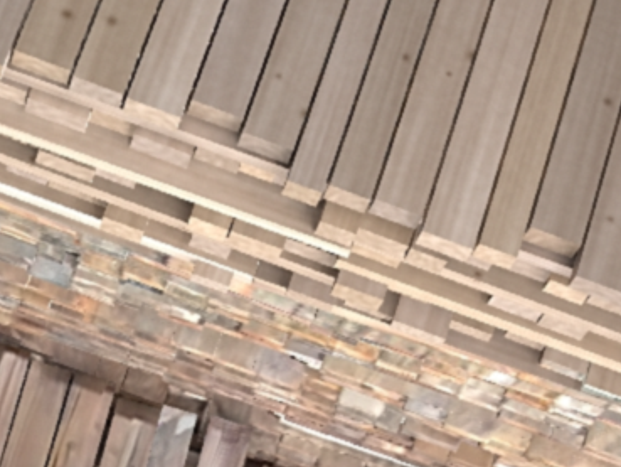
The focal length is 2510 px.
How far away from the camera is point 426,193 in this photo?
2641 mm

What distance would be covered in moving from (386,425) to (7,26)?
74.5cm

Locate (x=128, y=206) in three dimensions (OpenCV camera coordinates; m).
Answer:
(-0.201, -0.030, 2.785)

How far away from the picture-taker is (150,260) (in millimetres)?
2884

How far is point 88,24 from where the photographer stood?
2.644 meters

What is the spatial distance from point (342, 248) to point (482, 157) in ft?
0.580

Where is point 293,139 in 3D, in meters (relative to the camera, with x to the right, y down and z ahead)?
(-0.018, -0.098, 2.636)

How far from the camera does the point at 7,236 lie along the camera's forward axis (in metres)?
2.971

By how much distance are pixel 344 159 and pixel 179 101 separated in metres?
0.182

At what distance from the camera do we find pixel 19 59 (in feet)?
8.618

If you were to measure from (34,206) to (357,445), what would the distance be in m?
0.580

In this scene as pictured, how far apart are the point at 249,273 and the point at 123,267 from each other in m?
0.175

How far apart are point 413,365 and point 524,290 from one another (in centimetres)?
27.3

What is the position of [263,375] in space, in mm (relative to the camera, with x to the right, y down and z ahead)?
(-57, 171, 3036)

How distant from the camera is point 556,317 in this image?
2.725 metres

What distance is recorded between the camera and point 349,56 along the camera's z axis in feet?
8.827

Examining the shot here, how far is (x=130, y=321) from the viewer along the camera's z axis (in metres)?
3.025

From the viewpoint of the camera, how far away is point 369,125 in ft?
8.729
